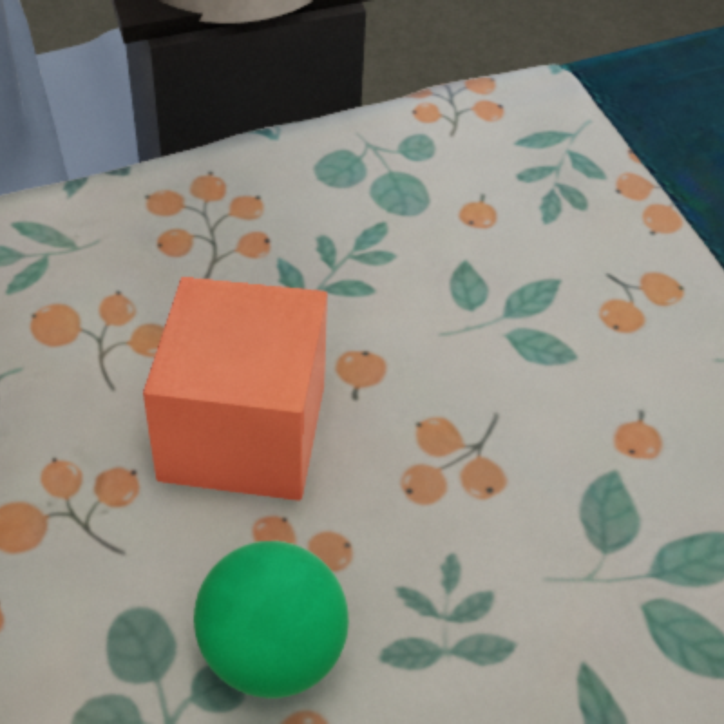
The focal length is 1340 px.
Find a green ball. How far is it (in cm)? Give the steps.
Location: (272, 619)
Edge pixels: (271, 541), (271, 698)
Apparent span = 698 - 541 = 157 px
Physical span ~ 6.1 cm
Depth = focal length * physical span / apparent span = 1340 * 6.1 / 157 = 52.1 cm
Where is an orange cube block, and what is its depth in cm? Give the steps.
Location: (218, 400)
Edge pixels: (220, 490), (247, 282)
Apparent span = sqrt((247 - 220)**2 + (490 - 282)**2) = 210 px
Physical span ~ 9.6 cm
Depth = focal length * physical span / apparent span = 1340 * 9.6 / 210 = 61.3 cm
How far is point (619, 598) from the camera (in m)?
0.578
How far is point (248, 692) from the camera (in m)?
0.531
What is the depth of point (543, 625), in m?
0.571
